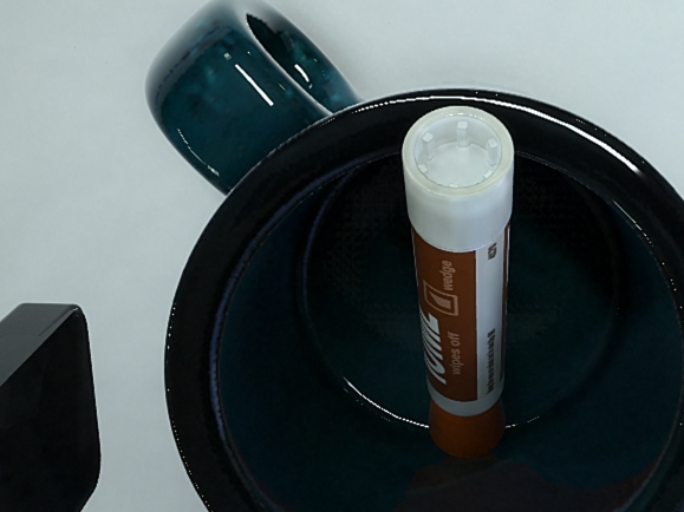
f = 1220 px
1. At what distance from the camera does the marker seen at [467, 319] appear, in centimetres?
22.8 centimetres.
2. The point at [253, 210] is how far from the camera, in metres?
I'd estimate 0.216 metres.
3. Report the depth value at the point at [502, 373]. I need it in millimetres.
262 millimetres.
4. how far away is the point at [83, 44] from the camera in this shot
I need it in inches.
Its depth is about 12.1 inches.
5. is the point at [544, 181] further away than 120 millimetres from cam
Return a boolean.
True
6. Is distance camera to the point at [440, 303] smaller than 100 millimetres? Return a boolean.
False
